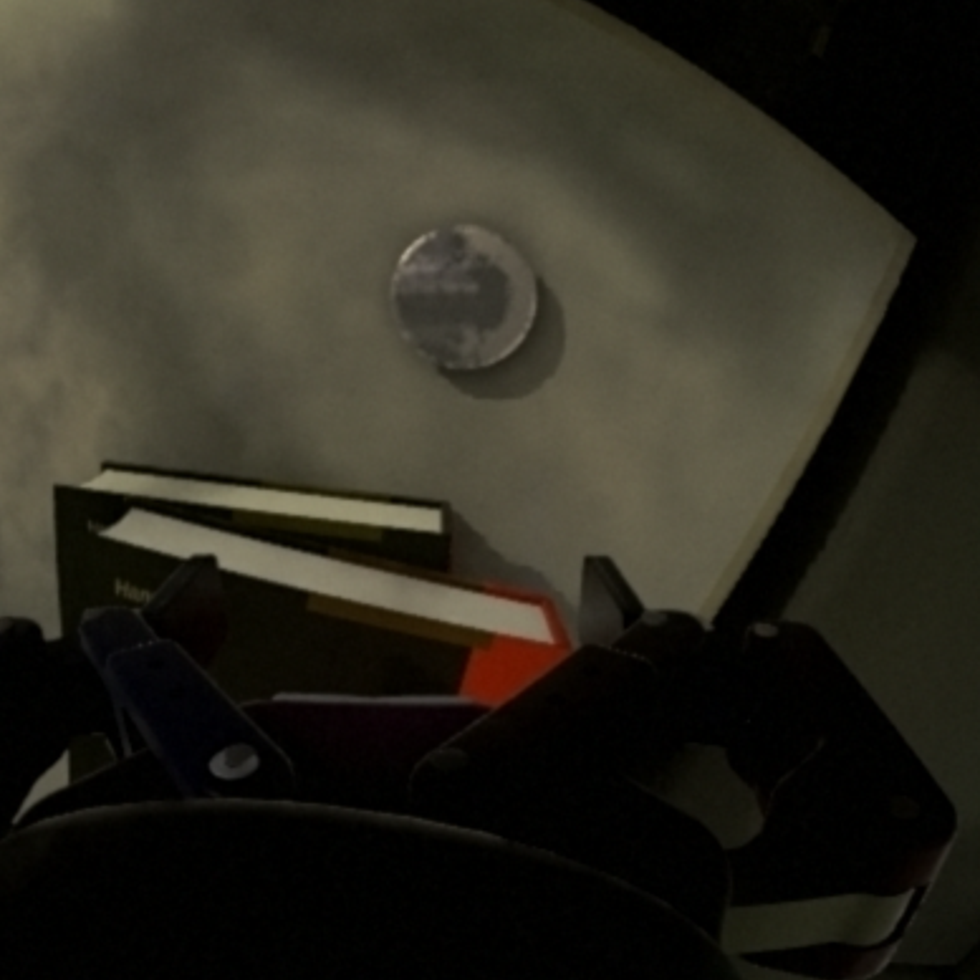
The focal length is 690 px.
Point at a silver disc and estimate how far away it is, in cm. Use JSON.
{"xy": [450, 322], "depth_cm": 29.1}
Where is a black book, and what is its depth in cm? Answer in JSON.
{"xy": [400, 536], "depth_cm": 24.0}
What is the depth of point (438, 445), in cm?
32.0
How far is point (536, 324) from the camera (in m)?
0.31
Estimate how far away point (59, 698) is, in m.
0.11
